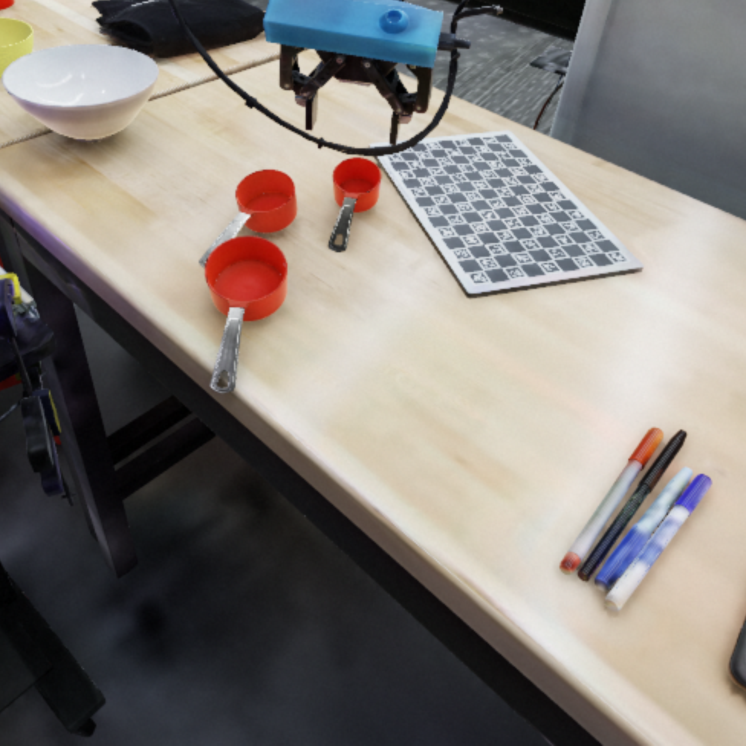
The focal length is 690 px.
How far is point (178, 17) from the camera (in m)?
0.543
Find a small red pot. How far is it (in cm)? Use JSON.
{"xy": [361, 181], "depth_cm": 78.5}
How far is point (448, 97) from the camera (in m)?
0.611
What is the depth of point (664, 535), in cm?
47.2
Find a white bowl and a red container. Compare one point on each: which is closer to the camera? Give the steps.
White bowl: pixel (57, 90), depth ≈ 86.4 cm
Red container: pixel (243, 294), depth ≈ 63.5 cm
Compare the depths: 63.5 < 86.4
Closer to the camera: red container
